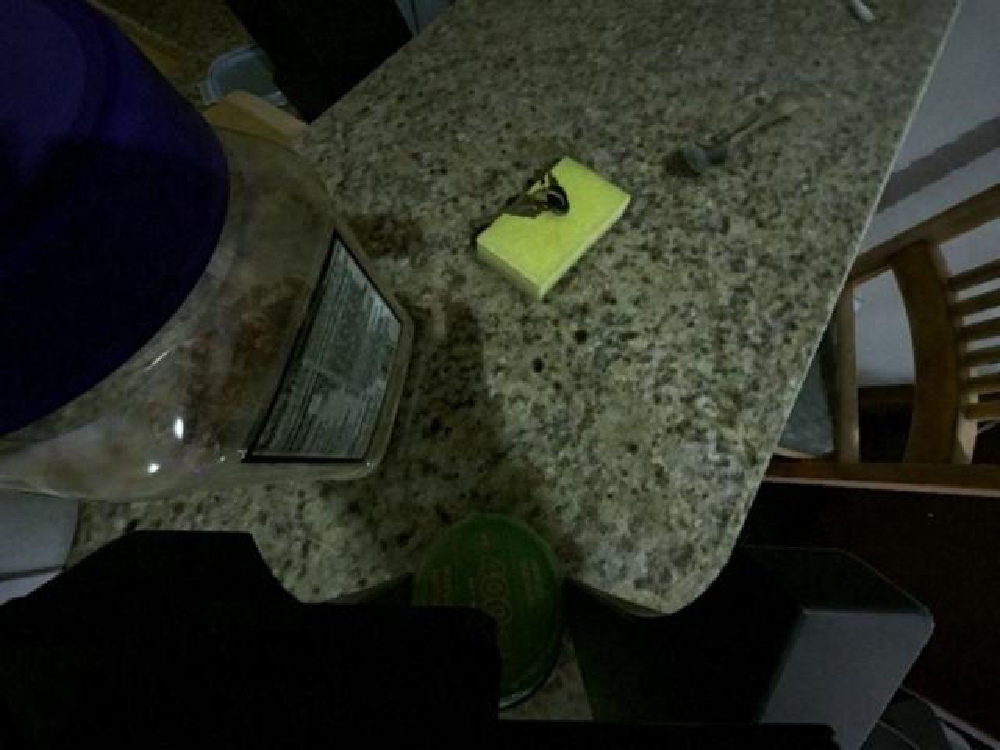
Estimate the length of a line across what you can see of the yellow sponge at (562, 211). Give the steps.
Real span ≈ 11.8 cm
Edge pixels: (502, 274), (598, 176)
Apparent span = √((598 - 502)² + (274 - 176)²) = 137 px
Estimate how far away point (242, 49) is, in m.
0.49
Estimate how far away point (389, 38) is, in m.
0.36
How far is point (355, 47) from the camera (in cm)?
33.9
